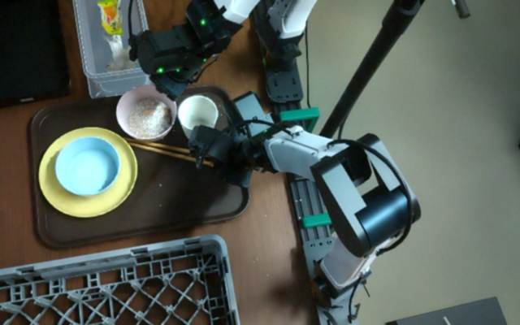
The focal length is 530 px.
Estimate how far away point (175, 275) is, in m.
1.013
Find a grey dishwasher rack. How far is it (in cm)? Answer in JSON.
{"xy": [51, 270], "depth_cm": 93.0}
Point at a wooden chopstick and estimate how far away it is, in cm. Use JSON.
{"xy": [188, 158], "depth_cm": 108.5}
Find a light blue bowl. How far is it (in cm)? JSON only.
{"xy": [82, 176], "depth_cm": 105.1}
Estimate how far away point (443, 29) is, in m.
2.208
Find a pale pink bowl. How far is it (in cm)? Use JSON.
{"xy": [135, 98], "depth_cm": 110.6}
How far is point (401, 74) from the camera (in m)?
2.112
